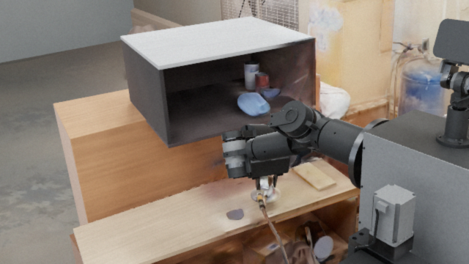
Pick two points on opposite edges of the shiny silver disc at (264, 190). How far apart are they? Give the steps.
Real size: about 9.5 cm
Edges: (253, 200), (272, 185)
Size in pixels = sqrt((272 - 253)^2 + (200 - 185)^2) = 24 px
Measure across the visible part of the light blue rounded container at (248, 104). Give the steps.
Real size: about 12.7 cm
Edges: (237, 104), (268, 104)
Size in pixels = 268 - 237 = 31 px
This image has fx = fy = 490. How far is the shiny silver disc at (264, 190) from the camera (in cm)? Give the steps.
Depth = focal length * real size / size in pixels = 490 * 9.5 / 24 = 194.0 cm
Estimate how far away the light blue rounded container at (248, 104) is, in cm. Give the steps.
Depth = focal length * real size / size in pixels = 490 * 12.7 / 31 = 200.7 cm
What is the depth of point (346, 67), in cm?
249.2
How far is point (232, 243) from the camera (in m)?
2.37
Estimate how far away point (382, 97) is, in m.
2.70
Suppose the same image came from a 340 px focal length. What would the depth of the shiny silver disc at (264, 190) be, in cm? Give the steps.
Depth = focal length * real size / size in pixels = 340 * 9.5 / 24 = 134.6 cm
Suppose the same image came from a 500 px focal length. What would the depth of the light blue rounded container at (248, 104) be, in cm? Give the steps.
Depth = focal length * real size / size in pixels = 500 * 12.7 / 31 = 204.8 cm
